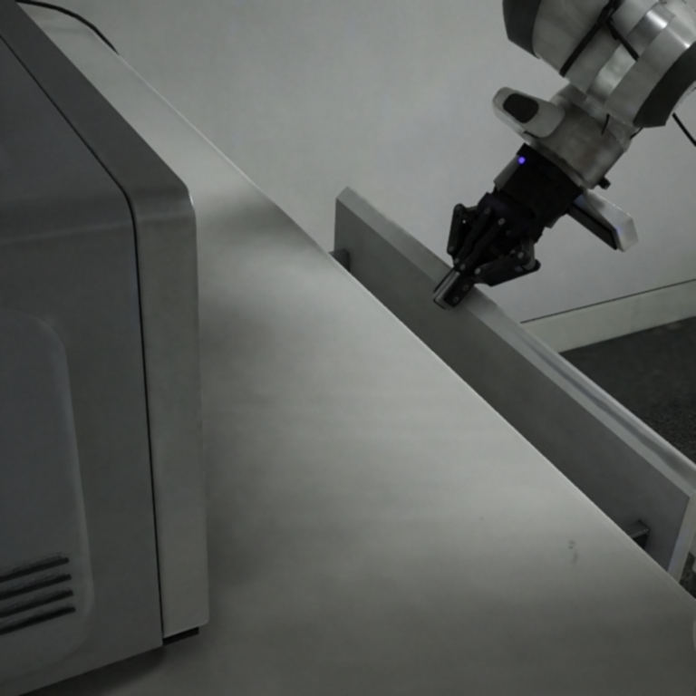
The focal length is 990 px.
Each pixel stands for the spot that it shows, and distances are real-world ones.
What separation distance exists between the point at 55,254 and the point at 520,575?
13.22 inches

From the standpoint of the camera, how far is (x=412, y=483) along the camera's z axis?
632mm

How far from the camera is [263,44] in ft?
5.591

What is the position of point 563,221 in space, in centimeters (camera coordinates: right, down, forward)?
(49.2, -28.9, 226.3)

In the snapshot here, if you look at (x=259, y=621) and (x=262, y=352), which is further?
(x=262, y=352)

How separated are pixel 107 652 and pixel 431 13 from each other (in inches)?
62.26

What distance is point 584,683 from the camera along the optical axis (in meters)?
0.505

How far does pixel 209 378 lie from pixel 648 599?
337 millimetres

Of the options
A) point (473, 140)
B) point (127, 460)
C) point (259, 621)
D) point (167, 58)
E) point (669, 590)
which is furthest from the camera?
point (473, 140)

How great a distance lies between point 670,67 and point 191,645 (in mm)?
599

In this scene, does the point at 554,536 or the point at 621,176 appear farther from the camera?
the point at 621,176

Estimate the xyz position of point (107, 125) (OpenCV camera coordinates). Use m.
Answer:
(-0.104, -0.096, 0.429)

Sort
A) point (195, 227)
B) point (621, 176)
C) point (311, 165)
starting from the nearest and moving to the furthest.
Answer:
point (195, 227)
point (311, 165)
point (621, 176)

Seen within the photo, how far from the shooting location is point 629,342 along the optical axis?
8.293 feet

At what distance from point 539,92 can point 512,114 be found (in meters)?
1.174

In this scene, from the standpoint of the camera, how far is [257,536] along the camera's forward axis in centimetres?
58.4

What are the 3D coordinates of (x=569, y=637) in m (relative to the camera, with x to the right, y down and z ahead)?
(0.119, 0.155, 0.530)

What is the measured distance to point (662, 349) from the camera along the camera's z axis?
2.506m

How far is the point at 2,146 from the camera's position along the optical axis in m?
0.402

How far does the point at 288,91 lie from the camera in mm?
1772

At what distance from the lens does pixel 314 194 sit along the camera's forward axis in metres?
1.907

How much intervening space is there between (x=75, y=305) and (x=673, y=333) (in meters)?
2.398

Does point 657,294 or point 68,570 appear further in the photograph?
point 657,294
